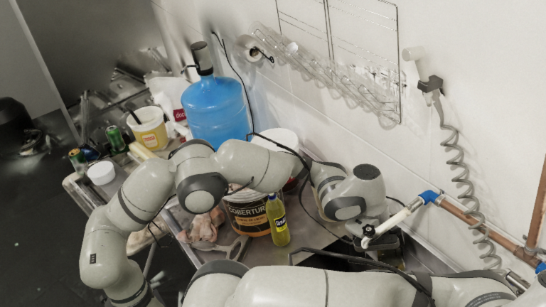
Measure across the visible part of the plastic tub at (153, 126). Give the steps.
Actual span ~ 15.6 cm
Edges: (132, 130), (164, 124)
Span in pixels = sqrt((164 - 132)**2 + (130 - 124)**2) = 33 px
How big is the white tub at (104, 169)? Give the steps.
Actual span ~ 10.6 cm
Edges: (90, 178), (113, 167)
Span in pixels = sqrt((113 - 90)**2 + (178 - 167)**2) = 25 px
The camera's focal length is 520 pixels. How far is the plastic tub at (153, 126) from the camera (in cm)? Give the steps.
Depth = focal length * actual span / span in pixels = 520 * 15.6 / 33 = 245.8 cm
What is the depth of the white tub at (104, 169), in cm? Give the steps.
Depth = focal length * actual span / span in pixels = 520 * 10.6 / 25 = 220.5 cm
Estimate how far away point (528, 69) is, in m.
0.968
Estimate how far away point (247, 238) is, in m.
1.790
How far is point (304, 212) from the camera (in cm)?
186.5
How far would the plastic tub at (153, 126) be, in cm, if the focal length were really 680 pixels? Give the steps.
Depth = focal length * actual span / span in pixels = 680 * 15.6 / 33 = 321.5 cm
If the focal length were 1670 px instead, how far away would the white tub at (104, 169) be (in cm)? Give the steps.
Depth = focal length * actual span / span in pixels = 1670 * 10.6 / 25 = 708.1 cm
